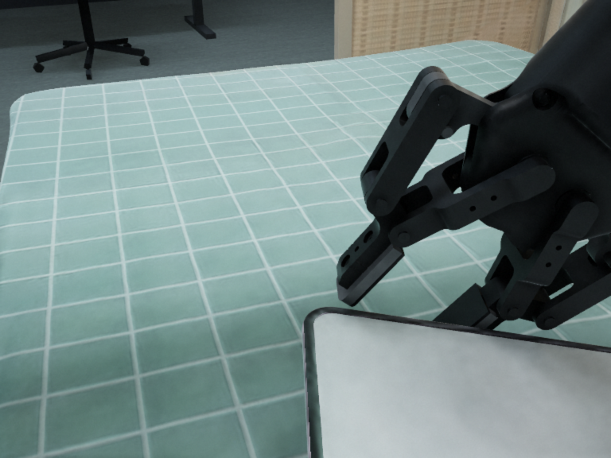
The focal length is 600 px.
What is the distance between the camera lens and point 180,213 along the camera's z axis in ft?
1.572

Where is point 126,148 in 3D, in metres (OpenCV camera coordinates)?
(-0.178, -0.080, 0.590)

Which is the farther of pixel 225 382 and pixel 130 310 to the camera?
pixel 130 310

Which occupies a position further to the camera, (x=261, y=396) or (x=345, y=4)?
(x=345, y=4)

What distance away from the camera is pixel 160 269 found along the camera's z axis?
1.343 ft

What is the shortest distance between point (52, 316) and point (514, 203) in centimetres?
27.8

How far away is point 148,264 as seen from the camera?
0.416 m

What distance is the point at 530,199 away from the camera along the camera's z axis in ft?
0.798

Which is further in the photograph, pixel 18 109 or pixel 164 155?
pixel 18 109

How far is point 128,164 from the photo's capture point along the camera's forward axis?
0.556 metres

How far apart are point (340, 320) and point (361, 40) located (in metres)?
0.943

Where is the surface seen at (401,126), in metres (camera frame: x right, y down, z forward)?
(0.038, -0.041, 0.235)

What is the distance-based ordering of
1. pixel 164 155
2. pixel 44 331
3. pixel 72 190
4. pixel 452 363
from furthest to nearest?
pixel 164 155 > pixel 72 190 > pixel 44 331 > pixel 452 363

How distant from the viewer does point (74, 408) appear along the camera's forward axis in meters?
0.304

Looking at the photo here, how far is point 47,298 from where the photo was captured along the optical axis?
0.383 m

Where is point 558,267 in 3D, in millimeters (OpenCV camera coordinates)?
(108, 16, 254)

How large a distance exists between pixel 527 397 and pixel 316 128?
0.436 meters

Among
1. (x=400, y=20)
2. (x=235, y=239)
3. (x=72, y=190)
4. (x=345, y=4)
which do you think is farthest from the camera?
(x=400, y=20)

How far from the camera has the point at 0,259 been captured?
0.420 metres

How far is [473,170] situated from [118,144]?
0.445m

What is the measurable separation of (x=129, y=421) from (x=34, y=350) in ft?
0.278

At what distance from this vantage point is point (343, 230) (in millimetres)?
456

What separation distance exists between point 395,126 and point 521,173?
0.053m
